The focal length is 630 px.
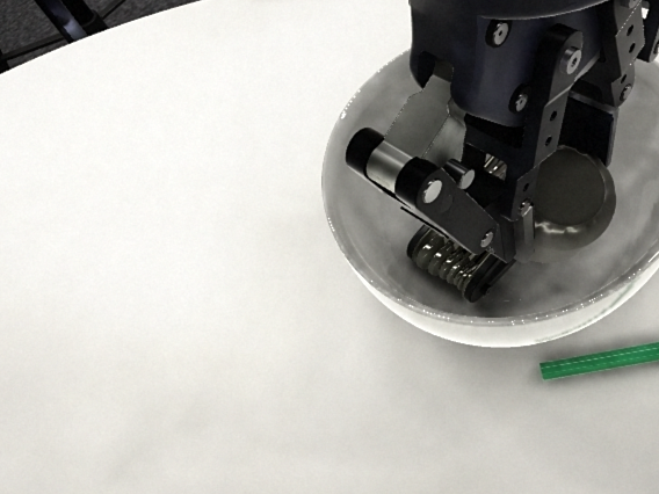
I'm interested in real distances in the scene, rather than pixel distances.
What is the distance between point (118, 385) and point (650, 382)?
269 mm

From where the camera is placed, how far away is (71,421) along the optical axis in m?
0.346

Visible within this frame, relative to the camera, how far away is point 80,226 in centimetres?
42.1

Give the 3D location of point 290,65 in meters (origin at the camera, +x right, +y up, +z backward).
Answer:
(-0.026, 0.125, -0.439)

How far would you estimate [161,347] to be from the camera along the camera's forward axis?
1.157 ft

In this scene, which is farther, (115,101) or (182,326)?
(115,101)

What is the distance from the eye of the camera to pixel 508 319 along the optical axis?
0.216 metres

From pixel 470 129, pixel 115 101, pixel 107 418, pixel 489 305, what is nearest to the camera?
pixel 470 129

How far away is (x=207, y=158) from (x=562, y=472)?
285mm

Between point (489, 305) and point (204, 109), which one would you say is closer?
point (489, 305)

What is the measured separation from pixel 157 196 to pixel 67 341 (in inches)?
4.10

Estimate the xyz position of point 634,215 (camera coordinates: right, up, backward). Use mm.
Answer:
(138, 15, -275)

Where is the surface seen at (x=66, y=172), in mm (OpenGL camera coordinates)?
(-182, 52, -453)

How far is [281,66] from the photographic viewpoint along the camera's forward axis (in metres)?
0.441

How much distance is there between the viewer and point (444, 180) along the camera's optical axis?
0.505ft

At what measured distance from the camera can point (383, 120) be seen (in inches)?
12.04

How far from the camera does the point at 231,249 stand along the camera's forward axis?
1.222 feet

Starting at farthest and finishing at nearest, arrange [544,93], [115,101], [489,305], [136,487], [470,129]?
[115,101]
[136,487]
[489,305]
[470,129]
[544,93]

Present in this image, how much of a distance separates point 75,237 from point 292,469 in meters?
0.221

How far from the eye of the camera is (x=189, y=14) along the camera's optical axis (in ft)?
1.657

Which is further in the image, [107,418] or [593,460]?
[107,418]

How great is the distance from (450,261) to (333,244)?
0.271 feet

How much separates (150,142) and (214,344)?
0.171m
